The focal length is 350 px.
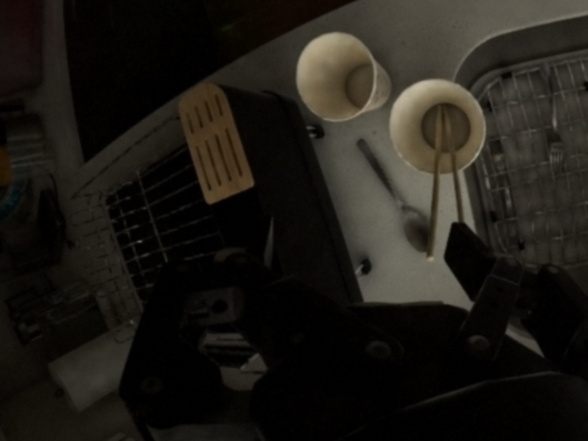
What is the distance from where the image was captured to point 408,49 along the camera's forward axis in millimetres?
369

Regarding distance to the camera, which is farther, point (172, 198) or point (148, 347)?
point (172, 198)

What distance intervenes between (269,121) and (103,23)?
3.626 feet

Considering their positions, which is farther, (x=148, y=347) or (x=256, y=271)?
(x=256, y=271)

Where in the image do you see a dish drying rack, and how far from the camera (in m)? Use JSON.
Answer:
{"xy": [146, 234], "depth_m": 0.625}

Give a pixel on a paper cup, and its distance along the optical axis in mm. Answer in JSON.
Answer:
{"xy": [331, 72], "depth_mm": 380}

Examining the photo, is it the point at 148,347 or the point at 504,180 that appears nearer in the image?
the point at 148,347

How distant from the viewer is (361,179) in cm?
44.3

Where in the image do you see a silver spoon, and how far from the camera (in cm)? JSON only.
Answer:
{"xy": [416, 224], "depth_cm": 41.9}

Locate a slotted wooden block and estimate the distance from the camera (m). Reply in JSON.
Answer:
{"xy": [210, 110], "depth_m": 0.299}

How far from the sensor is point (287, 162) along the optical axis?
0.348 metres

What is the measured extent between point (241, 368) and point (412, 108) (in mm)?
371

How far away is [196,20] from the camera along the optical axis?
1.401 m

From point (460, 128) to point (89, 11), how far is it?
4.121ft

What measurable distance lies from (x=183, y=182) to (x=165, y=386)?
490 mm

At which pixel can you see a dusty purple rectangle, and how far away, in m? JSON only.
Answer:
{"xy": [10, 67], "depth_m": 0.761}

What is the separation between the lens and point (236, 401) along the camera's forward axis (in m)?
0.072

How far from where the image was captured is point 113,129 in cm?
100.6

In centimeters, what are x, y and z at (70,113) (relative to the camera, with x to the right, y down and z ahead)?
(-65.6, -30.7, 84.0)

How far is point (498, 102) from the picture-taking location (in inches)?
20.47

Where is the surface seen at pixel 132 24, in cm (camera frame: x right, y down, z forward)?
(-63.0, -74.6, 109.5)

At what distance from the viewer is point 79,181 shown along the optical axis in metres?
0.835

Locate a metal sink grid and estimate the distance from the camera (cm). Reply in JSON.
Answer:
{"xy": [511, 186], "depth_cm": 52.0}
